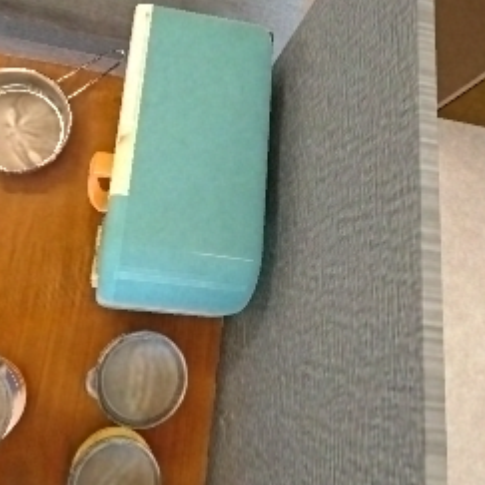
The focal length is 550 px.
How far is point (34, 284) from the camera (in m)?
0.470
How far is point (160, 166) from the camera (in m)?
0.362
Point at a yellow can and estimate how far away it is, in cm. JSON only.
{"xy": [114, 482], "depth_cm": 39.7}
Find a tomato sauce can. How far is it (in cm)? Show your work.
Pixel: (154, 388)
Endpoints: (106, 345), (173, 412)
Size in the image = sqrt((173 - 106)^2 + (412 - 345)^2) = 95 px
Physical size: about 6.7 cm
Distance from the camera = focal length * physical size / size in the image = 550 * 6.7 / 95 = 38.8 cm
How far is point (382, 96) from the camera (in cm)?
26.1
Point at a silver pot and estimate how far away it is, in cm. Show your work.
Pixel: (4, 132)
Endpoints: (35, 69), (50, 161)
Size in the image = sqrt((50 - 35)^2 + (161 - 69)^2) = 93 px
Physical size: about 8.4 cm
Distance from the camera = focal length * physical size / size in the image = 550 * 8.4 / 93 = 49.7 cm
